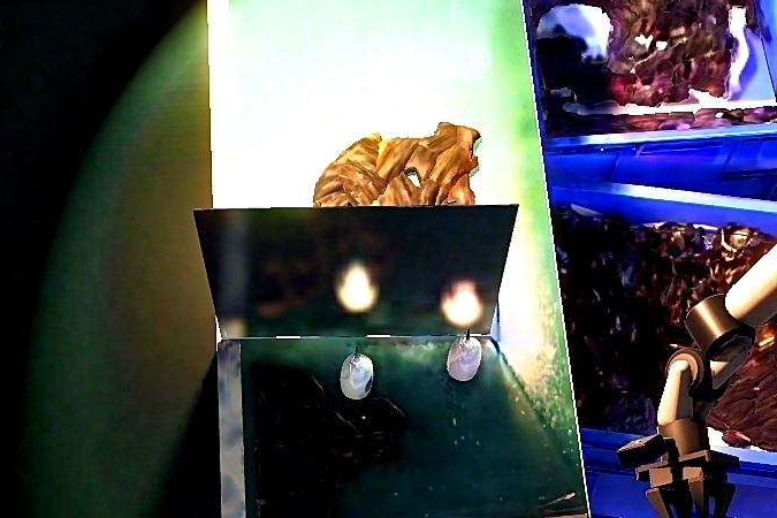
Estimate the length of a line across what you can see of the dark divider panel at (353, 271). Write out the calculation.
Real span ~ 33.4 cm
Edges: (207, 273), (504, 269)
Span in pixels = sqrt((504 - 207)**2 + (273 - 269)**2) = 297 px
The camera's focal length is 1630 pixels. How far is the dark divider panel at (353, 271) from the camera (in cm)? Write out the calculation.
Depth = focal length * real span / span in pixels = 1630 * 33.4 / 297 = 183.3 cm
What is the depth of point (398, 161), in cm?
212.8
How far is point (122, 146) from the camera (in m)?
2.172
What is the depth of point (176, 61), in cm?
223.2
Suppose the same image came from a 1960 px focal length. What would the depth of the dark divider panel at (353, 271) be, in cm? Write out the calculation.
Depth = focal length * real span / span in pixels = 1960 * 33.4 / 297 = 220.4 cm
